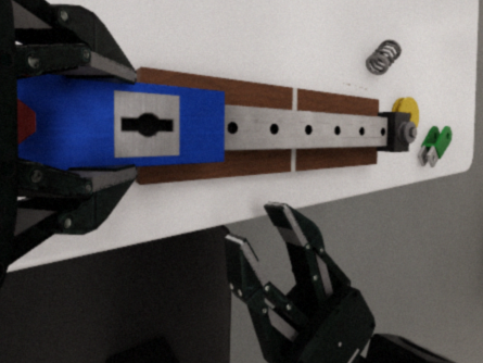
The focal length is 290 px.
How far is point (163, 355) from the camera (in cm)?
72.8
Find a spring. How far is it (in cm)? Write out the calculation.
Position in the image: (397, 47)
Opposite edges: (370, 71), (398, 43)
Size in pixels = √((398 − 370)² + (71 − 43)²) = 40 px
Actual size ≈ 4.9 cm
Distance = focal length × actual size ÷ size in pixels = 290 × 4.9 ÷ 40 = 35.5 cm
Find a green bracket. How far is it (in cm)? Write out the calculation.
Position in the image: (434, 150)
Opposite edges: (423, 166), (445, 126)
Size in pixels = √((445 − 423)² + (166 − 126)²) = 46 px
Actual size ≈ 7.7 cm
Distance = focal length × actual size ÷ size in pixels = 290 × 7.7 ÷ 46 = 48.5 cm
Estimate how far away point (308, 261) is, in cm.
23.9
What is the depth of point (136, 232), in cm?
22.6
